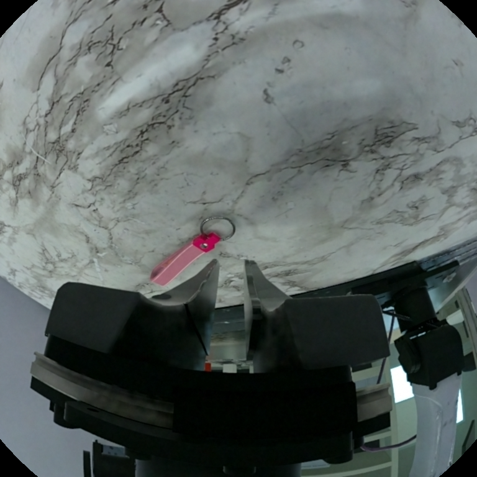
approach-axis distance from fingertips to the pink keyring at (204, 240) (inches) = 1.4
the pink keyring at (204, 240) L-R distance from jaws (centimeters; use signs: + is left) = 2.7
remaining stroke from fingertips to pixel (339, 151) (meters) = 0.047
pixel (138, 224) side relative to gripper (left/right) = left
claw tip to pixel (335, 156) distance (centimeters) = 9.9
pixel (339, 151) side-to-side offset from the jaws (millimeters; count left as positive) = -71
